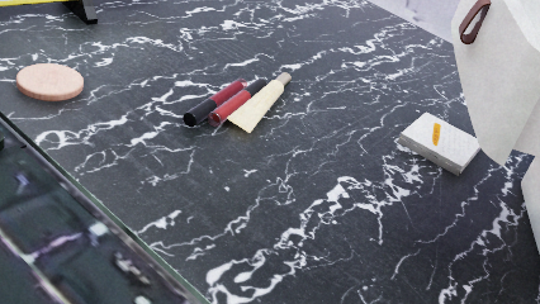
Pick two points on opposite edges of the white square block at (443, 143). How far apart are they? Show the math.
Actual size ~ 7.8 cm
Opposite edges: (410, 125), (471, 159)
Size in the image = sqrt((471 - 410)**2 + (159 - 125)**2) = 70 px
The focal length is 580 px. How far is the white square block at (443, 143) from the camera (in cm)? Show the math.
Distance = focal length * actual size / size in the image = 580 * 7.8 / 70 = 64.6 cm
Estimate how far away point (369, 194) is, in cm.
56.3
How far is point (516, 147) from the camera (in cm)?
37.5
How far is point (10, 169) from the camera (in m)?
0.468
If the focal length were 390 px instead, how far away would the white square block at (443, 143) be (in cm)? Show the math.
Distance = focal length * actual size / size in the image = 390 * 7.8 / 70 = 43.5 cm
